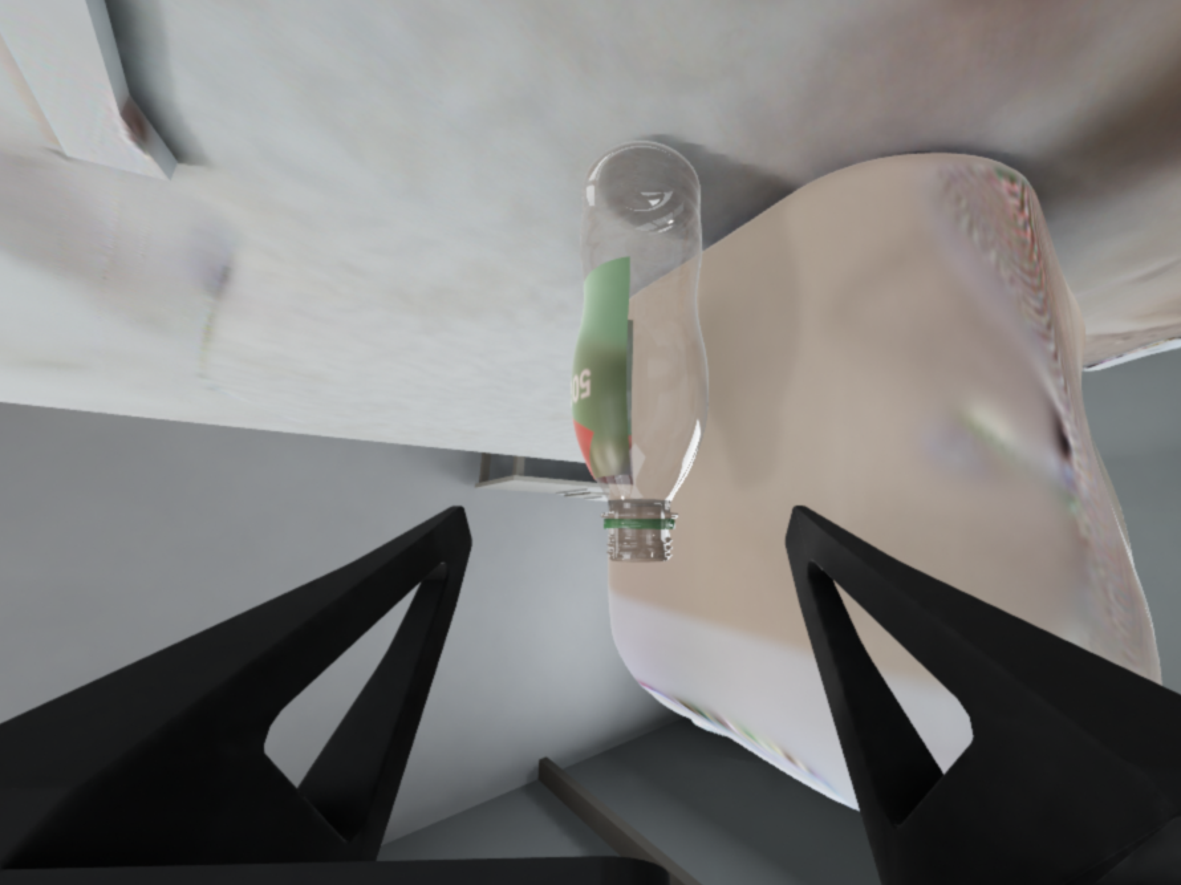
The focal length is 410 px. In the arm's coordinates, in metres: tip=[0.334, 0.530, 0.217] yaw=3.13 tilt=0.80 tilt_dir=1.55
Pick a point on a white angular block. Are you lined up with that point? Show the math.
White angular block: at (86, 65)
Spot straight below the gripper: (635, 51)
Error right in the image ~ -0.203 m
Error up in the image ~ -0.002 m
Image right, in the arm's axes = (cos(yaw), sin(yaw)) = (cos(3.13), sin(3.13)) = (-1.000, 0.012)
Image up, in the arm's axes = (-sin(yaw), cos(yaw)) = (-0.012, -1.000)
Move = error right * image right + error up * image up = -0.203 * (-1.000, 0.012) + (-0.002) * (-0.012, -1.000) = (0.203, 0.000) m
Goal = tip + move = (0.334, 0.530) + (0.203, 0.000) = (0.537, 0.530) m
Distance to move = sqrt(0.203**2 + 0.000**2) = 0.203 m
Lined up (within 0.02 m)? 0.203 >= 0.02, so no
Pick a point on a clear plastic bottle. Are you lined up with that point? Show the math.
Clear plastic bottle: at (621, 400)
Spot straight below the gripper: (635, 51)
Error right in the image ~ -0.004 m
Error up in the image ~ -0.032 m
Image right, in the arm's axes = (cos(yaw), sin(yaw)) = (cos(3.13), sin(3.13)) = (-1.000, 0.012)
Image up, in the arm's axes = (-sin(yaw), cos(yaw)) = (-0.012, -1.000)
Move = error right * image right + error up * image up = -0.004 * (-1.000, 0.012) + (-0.032) * (-0.012, -1.000) = (0.004, 0.032) m
Goal = tip + move = (0.334, 0.530) + (0.004, 0.032) = (0.338, 0.562) m
Distance to move = sqrt(0.004**2 + 0.032**2) = 0.032 m
Lined up (within 0.02 m)? 0.032 >= 0.02, so no
